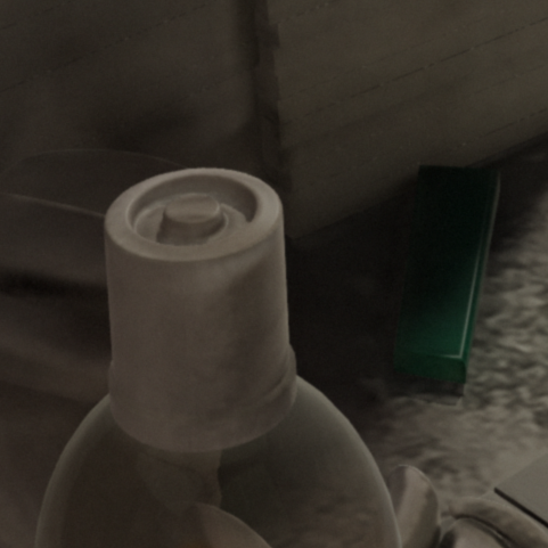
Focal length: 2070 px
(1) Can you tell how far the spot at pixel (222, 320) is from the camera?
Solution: 0.319 meters
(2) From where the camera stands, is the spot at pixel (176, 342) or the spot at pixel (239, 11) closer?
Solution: the spot at pixel (176, 342)
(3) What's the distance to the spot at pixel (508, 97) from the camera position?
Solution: 0.721 meters
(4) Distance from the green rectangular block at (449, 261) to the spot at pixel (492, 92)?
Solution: 0.082 meters
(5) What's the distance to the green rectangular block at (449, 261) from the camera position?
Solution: 0.661 meters
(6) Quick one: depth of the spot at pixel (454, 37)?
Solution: 0.692 meters
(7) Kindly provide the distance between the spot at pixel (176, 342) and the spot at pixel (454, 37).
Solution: 0.389 meters
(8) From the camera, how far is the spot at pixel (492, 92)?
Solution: 0.715 meters
